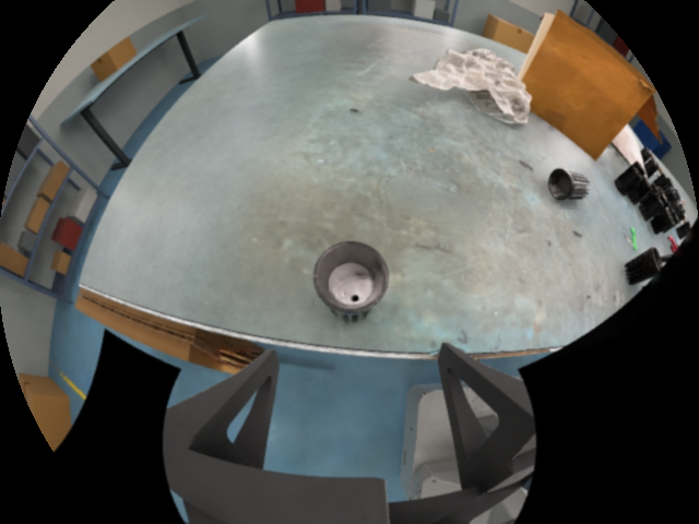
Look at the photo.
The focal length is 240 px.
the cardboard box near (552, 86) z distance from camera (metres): 0.284
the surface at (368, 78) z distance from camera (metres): 0.381
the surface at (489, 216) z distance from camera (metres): 0.262
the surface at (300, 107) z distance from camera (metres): 0.341
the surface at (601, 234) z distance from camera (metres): 0.257
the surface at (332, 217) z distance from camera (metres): 0.260
